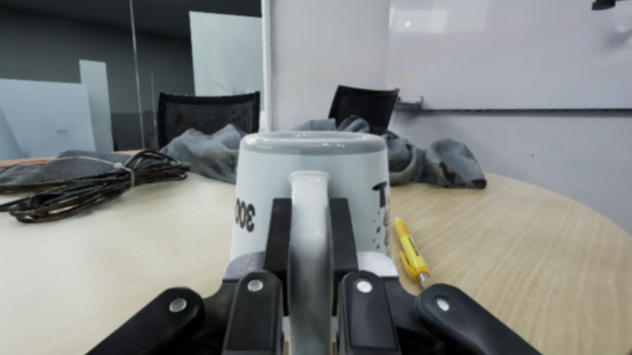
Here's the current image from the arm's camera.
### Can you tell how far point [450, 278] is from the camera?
10 inches

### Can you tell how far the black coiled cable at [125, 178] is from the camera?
18 inches

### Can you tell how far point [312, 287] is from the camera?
4 inches

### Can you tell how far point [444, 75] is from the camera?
62 inches

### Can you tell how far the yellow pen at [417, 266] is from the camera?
10 inches

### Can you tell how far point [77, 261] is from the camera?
11 inches

